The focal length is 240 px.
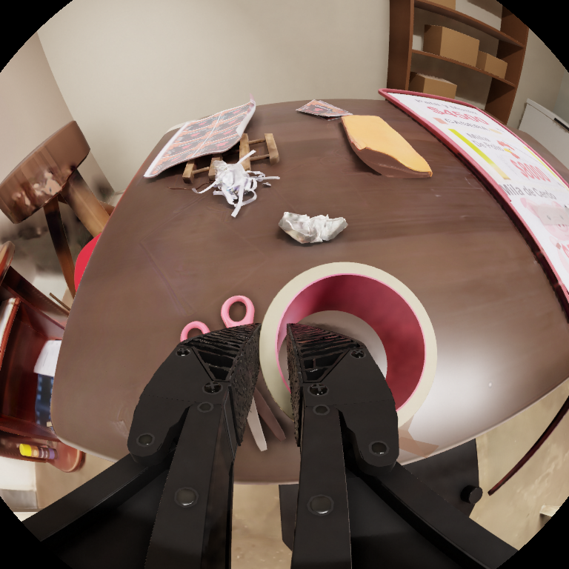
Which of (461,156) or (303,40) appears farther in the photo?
(303,40)

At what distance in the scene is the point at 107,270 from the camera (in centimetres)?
27.4

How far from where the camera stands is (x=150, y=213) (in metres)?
0.33

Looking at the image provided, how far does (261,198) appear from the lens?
30.7 centimetres

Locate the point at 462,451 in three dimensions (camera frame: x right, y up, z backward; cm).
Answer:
(50.4, -47.3, -44.5)

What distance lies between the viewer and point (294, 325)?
11.8 centimetres

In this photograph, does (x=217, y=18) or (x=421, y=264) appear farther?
(x=217, y=18)

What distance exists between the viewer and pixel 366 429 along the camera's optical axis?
4.4 centimetres

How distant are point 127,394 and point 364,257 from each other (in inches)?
10.72

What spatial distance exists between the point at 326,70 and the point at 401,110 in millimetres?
1327

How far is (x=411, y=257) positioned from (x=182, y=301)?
0.796ft

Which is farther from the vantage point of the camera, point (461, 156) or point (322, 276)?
point (461, 156)

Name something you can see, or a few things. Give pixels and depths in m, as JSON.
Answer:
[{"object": "framed price sign board", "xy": [473, 138], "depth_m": 0.373}, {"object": "tape roll", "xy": [403, 374], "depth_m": 0.123}, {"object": "pink handled scissors", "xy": [255, 426], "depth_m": 0.160}, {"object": "uncut flyer sheet", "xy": [208, 140], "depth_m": 0.423}, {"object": "folded orange cloth", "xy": [368, 144], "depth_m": 0.342}]

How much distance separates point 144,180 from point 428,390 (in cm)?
52.4

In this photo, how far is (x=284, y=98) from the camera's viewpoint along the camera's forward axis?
1.47m

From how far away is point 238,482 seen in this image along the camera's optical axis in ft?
0.46

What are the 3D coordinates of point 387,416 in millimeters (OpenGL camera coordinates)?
(24, -30, -47)

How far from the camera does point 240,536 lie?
1.838 feet
